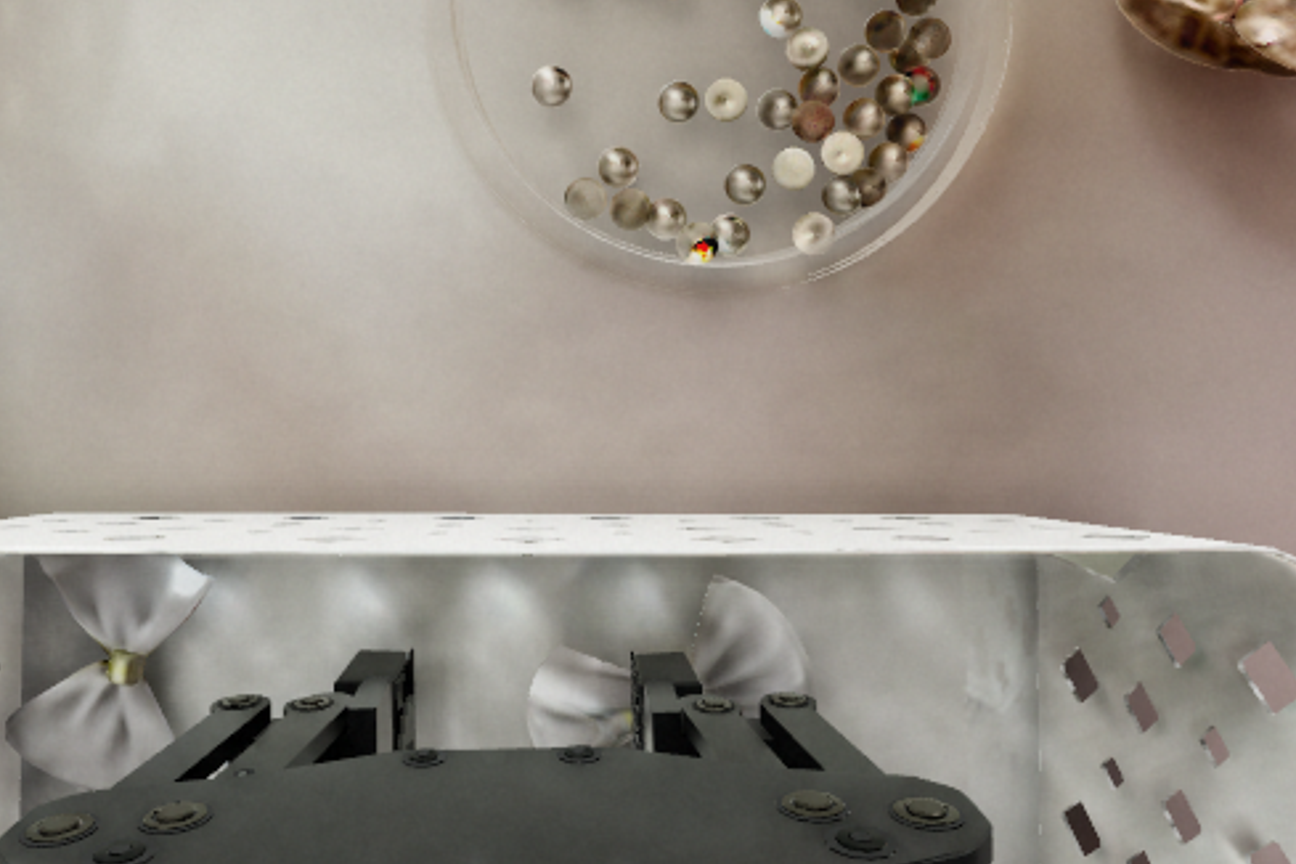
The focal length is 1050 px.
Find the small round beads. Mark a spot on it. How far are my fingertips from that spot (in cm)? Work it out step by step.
Where the fingertips would meet: pixel (523, 698), depth ≈ 16.8 cm
Small round beads: pixel (923, 83), depth ≈ 17.6 cm
Ahead = object depth - fingertip depth = 17.6 - 16.8 = 0.8 cm
Right of the fingertips ≈ 6.6 cm
Down from the fingertips ≈ -10.0 cm
Total distance = √(ahead² + right² + down²) = √(0.8² + 6.6² + (-10.0)²) = 12.0 cm
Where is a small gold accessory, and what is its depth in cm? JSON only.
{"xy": [1215, 30], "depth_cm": 17.3}
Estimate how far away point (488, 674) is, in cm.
17.6
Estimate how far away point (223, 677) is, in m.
0.17
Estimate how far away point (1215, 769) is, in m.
0.14
